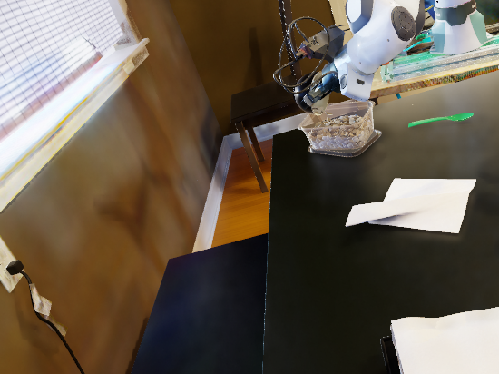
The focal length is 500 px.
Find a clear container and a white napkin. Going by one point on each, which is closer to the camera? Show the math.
Clear container: at (326, 135), depth: about 123.6 cm
White napkin: at (435, 194), depth: about 92.9 cm
Depths: 92.9 < 123.6
Closer to the camera: white napkin
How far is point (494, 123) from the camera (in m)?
1.14
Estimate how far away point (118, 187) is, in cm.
174.3
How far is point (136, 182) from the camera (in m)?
1.90
